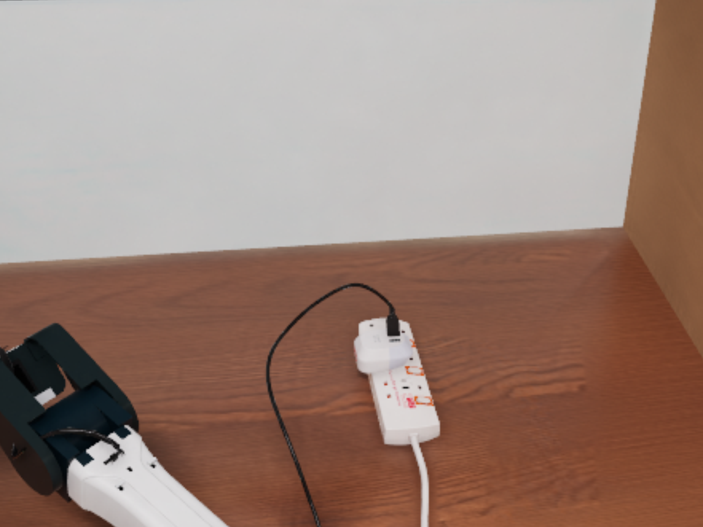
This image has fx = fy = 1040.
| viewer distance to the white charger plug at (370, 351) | 125 centimetres |
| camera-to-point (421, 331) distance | 137 centimetres |
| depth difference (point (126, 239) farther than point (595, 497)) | 37 centimetres |
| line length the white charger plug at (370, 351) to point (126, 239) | 44 centimetres |
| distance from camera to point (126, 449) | 89 centimetres |
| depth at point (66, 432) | 88 centimetres |
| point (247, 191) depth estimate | 148 centimetres |
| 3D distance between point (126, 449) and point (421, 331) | 56 centimetres |
